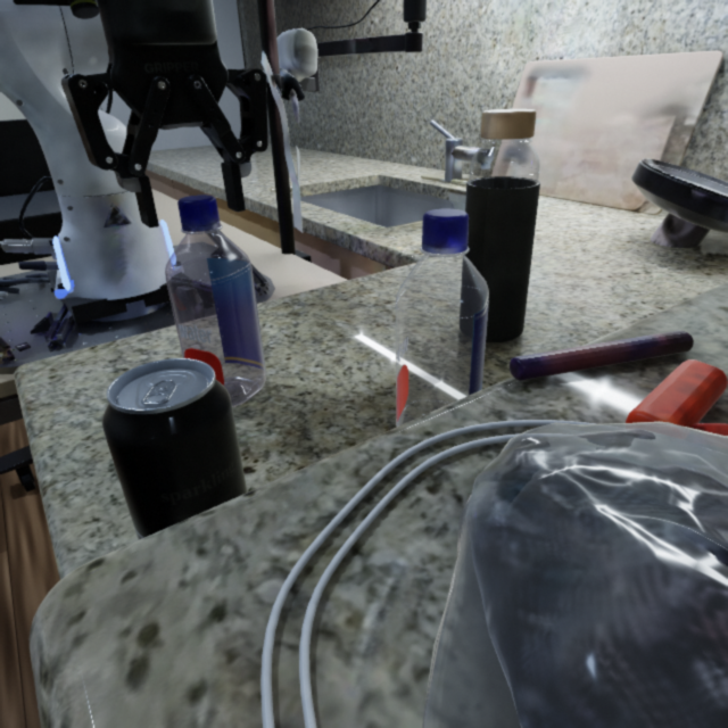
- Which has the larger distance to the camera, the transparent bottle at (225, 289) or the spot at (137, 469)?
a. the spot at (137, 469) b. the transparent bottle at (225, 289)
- b.
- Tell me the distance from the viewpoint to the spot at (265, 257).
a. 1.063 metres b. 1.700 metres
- a.
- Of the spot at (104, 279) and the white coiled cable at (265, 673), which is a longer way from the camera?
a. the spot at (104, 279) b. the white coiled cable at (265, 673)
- a.
